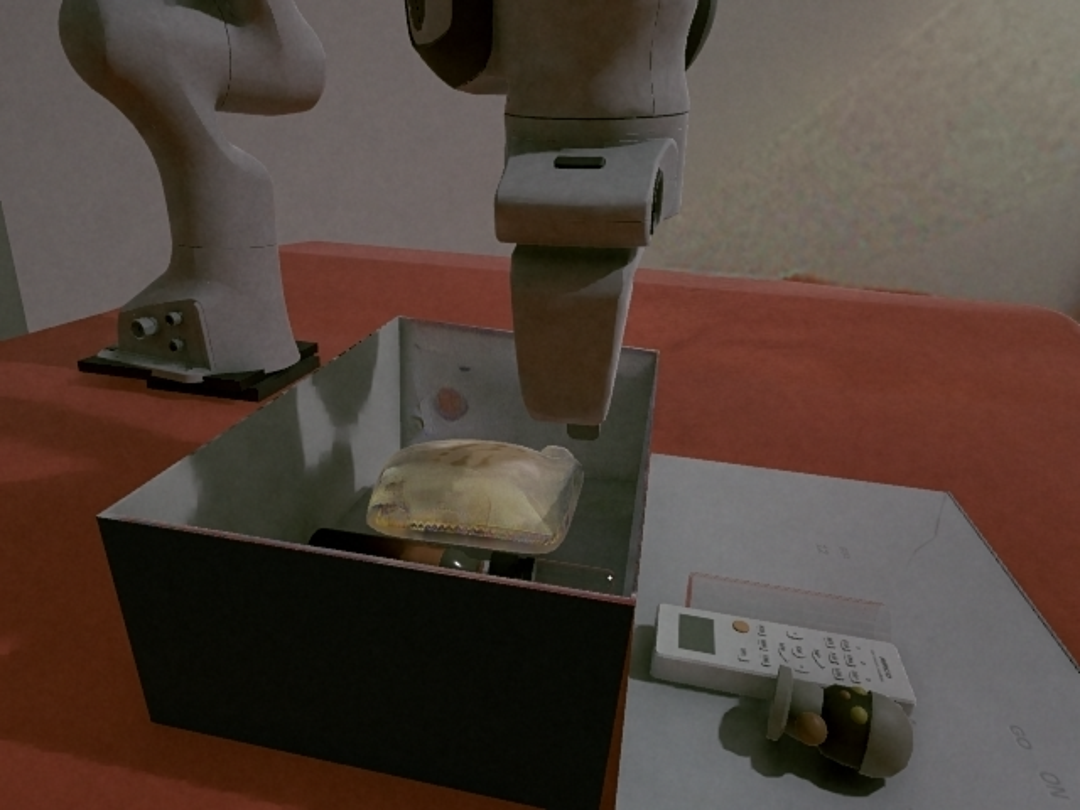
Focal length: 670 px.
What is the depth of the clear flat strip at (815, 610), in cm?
35.8
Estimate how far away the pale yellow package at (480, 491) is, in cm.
50.6
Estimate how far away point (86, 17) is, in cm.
59.6
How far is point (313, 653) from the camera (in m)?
0.299
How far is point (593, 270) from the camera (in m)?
0.270
